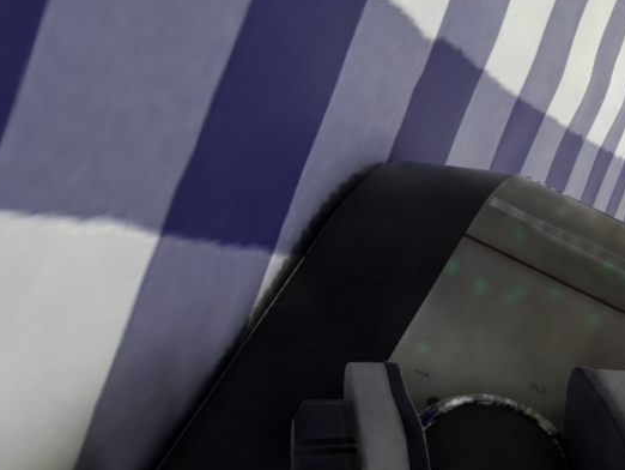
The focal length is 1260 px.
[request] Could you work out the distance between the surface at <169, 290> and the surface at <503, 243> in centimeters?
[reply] 5.8 centimeters.
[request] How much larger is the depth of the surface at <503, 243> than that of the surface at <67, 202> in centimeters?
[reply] 6.3 centimeters.
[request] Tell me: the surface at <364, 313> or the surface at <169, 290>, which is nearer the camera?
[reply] The surface at <169, 290>.
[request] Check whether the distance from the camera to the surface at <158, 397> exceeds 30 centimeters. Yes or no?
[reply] No.
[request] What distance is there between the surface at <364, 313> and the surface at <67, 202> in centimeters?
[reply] 6.8 centimeters.
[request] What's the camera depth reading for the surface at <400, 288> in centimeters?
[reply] 19.2 centimeters.
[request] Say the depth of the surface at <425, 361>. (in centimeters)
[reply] 18.4 centimeters.
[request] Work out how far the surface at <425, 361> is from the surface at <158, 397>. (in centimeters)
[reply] 3.9 centimeters.
